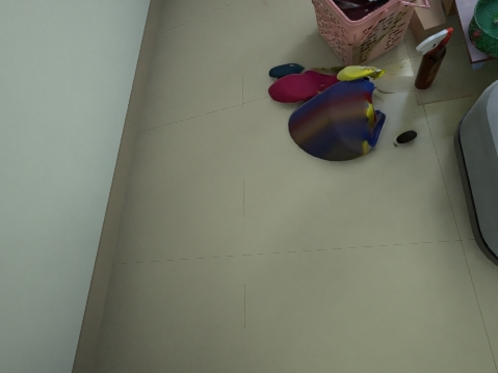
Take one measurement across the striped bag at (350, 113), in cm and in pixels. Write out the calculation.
Actual size ~ 40.1 cm
Endpoints: (292, 112), (385, 114)
Size in pixels = sqrt((385 - 292)**2 + (114 - 112)**2) = 93 px
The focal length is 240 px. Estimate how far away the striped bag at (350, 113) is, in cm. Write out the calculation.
Depth = focal length * actual size / size in pixels = 240 * 40.1 / 93 = 103.5 cm
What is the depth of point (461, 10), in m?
0.854
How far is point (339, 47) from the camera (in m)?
1.117
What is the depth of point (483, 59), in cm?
78.7
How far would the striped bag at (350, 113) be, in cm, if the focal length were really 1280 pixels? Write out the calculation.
Depth = focal length * actual size / size in pixels = 1280 * 40.1 / 93 = 551.9 cm
